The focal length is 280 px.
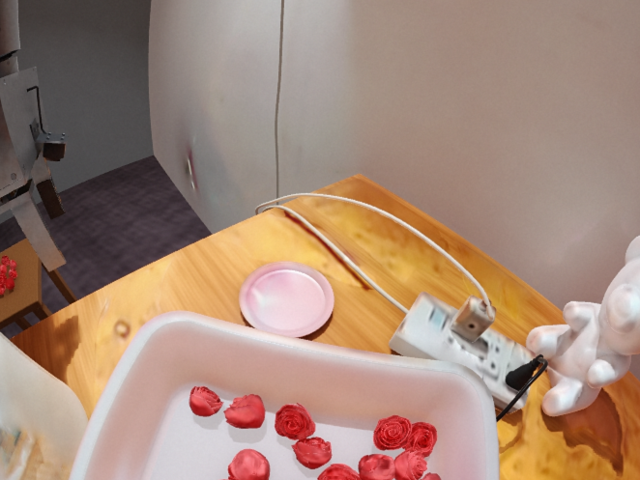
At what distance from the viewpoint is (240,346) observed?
0.200 m

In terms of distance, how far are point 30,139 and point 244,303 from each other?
276 mm

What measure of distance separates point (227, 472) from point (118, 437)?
9.2 cm

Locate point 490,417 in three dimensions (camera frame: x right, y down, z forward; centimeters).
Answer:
(13.0, 13.6, 15.7)

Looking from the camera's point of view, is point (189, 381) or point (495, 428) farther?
point (189, 381)

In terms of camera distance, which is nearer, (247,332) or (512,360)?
(247,332)

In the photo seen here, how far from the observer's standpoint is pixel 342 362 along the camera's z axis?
0.636ft

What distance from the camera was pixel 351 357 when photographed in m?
0.192

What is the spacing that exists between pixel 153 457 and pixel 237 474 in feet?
0.266

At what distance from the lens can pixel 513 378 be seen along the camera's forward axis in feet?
0.696

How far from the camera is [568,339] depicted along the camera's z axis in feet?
0.738

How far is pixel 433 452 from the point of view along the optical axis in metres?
0.187

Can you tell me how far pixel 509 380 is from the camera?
0.707 ft

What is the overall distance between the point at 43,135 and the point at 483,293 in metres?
0.452

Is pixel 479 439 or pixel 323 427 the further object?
pixel 323 427

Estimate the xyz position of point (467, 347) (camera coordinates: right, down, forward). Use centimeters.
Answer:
(15.3, 11.2, 25.1)

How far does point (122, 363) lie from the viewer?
161 millimetres

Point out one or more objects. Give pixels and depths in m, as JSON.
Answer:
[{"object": "white cable", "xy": [350, 262], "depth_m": 0.327}, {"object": "red rose", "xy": [309, 458], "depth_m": 0.169}, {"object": "round pink dish", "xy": [304, 305], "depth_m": 0.308}, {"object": "white bear figurine", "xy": [612, 335], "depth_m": 0.162}]
